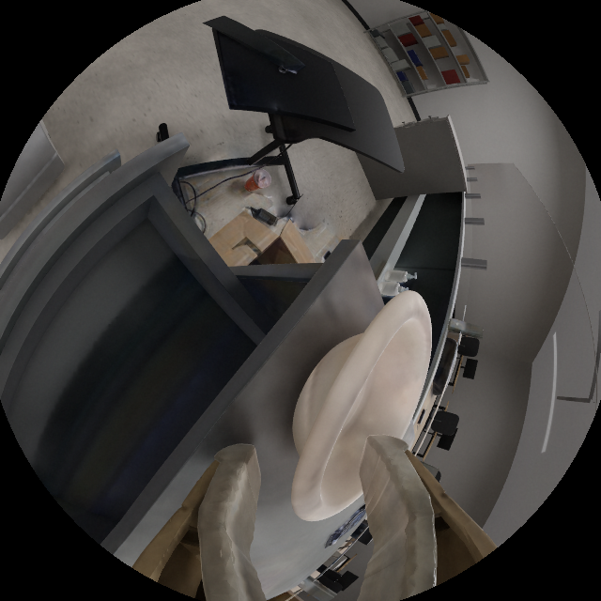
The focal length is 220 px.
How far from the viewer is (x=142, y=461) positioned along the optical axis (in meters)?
0.215

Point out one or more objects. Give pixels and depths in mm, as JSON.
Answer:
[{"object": "dark grey strip", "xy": [279, 54], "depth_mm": 225}, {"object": "bowl", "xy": [357, 377], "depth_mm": 67}, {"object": "black rectangular slab", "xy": [238, 69], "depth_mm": 209}]

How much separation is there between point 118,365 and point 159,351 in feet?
0.207

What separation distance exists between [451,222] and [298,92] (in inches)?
54.36

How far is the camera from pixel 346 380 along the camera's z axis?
65mm

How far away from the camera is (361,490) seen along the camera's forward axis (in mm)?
107

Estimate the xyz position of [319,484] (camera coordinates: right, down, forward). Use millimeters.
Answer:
(8, 72, 64)

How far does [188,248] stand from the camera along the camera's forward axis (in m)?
0.196

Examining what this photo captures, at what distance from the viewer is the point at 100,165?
21.9 centimetres

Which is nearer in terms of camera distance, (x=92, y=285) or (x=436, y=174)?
(x=92, y=285)

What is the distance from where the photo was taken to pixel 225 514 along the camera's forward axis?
0.121ft

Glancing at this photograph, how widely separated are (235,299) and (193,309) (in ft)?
0.311

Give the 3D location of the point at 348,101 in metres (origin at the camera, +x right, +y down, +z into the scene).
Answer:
(0.141, -0.581, 0.439)

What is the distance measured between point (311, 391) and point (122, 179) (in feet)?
0.677

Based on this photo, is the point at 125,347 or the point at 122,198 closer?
the point at 122,198

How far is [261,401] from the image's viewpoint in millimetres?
95

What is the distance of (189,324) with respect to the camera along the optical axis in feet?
0.900

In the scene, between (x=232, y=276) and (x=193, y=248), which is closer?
(x=193, y=248)
